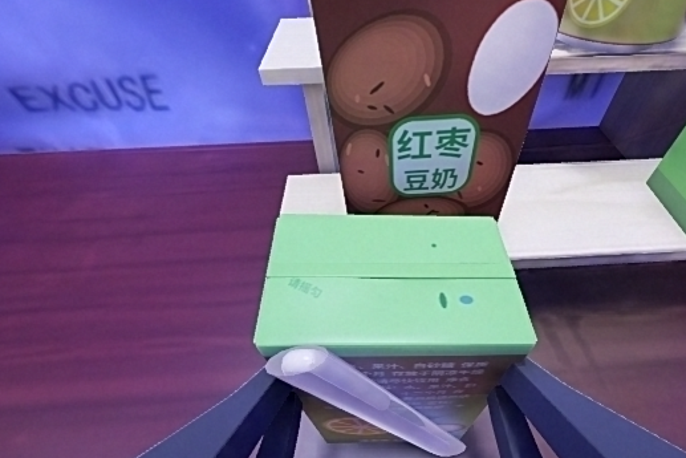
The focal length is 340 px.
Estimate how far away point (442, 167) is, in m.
0.12
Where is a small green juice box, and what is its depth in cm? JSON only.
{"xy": [390, 295], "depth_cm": 8.4}
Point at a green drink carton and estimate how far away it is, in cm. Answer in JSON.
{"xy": [461, 35], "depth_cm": 8.7}
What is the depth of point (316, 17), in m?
0.08
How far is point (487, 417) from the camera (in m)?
0.16
